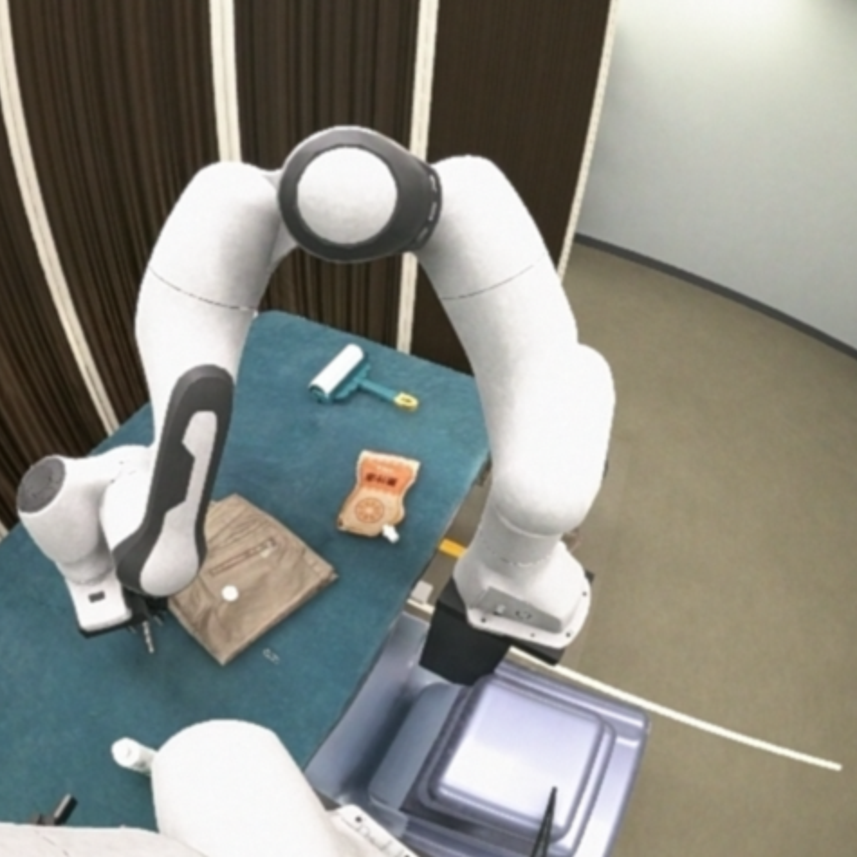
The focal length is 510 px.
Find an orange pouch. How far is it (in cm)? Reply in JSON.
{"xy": [379, 504], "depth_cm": 86.1}
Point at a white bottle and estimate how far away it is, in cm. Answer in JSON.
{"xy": [130, 751], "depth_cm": 46.7}
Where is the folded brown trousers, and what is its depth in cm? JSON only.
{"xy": [267, 594], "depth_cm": 72.5}
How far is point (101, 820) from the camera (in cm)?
46.1
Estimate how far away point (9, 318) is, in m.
1.05
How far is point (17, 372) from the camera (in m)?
1.12
